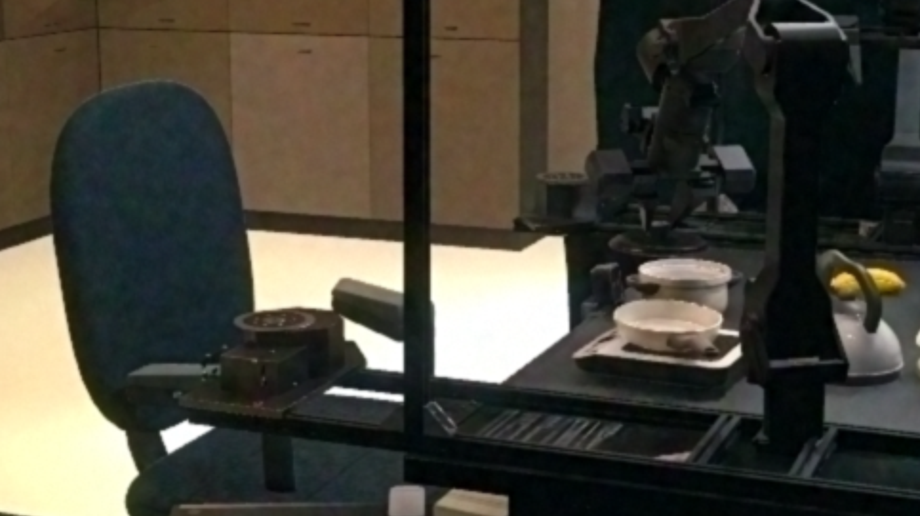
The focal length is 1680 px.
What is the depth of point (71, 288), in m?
2.237
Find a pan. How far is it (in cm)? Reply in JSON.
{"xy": [682, 322], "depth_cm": 188.0}
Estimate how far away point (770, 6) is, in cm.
158.8
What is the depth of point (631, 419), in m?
1.683
